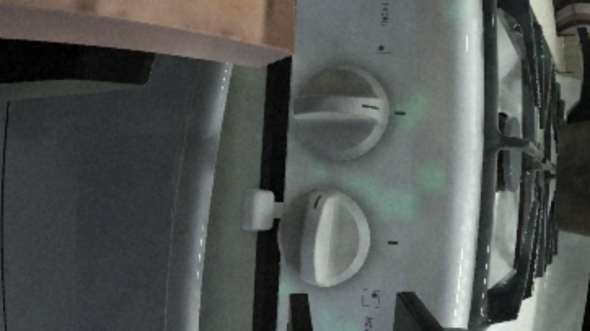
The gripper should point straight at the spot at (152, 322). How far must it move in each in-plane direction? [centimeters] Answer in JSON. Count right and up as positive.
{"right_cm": -13.1, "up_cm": -10.2}
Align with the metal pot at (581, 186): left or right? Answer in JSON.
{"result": "right"}
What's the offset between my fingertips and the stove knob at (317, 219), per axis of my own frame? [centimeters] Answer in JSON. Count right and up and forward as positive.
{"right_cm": -0.5, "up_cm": 1.5, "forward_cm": 8.6}
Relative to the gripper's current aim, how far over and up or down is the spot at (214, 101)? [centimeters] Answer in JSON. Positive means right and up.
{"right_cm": -6.6, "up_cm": 7.7}
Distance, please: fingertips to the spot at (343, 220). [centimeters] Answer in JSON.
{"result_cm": 9.7}
